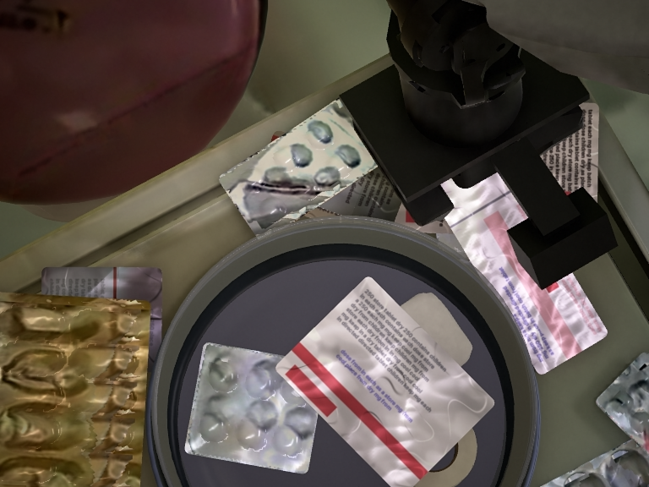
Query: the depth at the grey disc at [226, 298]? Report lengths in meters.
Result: 1.32
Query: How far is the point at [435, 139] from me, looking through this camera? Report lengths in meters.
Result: 1.22
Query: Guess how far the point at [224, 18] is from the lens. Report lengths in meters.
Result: 1.86
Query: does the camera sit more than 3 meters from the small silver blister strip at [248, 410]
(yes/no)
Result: No
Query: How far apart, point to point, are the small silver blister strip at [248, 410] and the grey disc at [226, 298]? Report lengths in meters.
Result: 0.06
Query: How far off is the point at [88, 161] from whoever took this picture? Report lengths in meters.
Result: 1.84
